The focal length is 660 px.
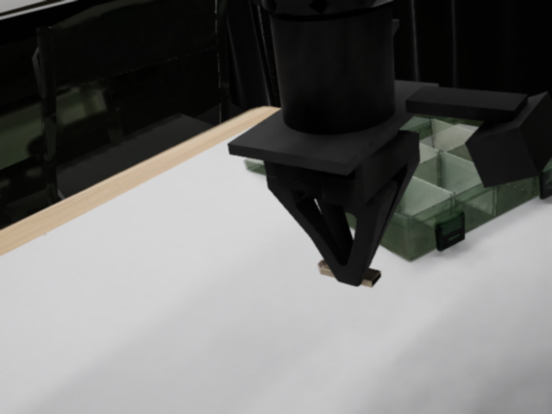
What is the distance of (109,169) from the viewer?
1396mm

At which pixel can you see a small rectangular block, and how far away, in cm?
(374, 275), 37.1 cm

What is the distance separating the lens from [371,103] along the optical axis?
0.305 m

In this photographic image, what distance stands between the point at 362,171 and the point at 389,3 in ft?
0.252

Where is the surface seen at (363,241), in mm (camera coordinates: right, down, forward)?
(45, 18, 340)

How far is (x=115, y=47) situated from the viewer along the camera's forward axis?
3.747ft

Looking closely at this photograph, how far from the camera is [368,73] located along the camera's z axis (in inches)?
11.71

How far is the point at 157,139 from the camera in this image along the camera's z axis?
150.5cm

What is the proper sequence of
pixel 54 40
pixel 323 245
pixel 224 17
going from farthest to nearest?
pixel 224 17, pixel 54 40, pixel 323 245

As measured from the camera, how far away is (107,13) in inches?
43.95

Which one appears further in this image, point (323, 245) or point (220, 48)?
point (220, 48)

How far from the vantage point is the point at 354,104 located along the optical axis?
30.2 centimetres

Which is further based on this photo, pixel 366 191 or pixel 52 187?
pixel 52 187

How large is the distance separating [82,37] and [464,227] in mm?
810

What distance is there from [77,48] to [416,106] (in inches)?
36.15

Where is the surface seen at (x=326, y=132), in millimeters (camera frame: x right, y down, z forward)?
(24, -35, 309)

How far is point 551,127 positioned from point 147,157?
120.8 cm

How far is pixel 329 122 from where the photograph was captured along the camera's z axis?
30.6cm
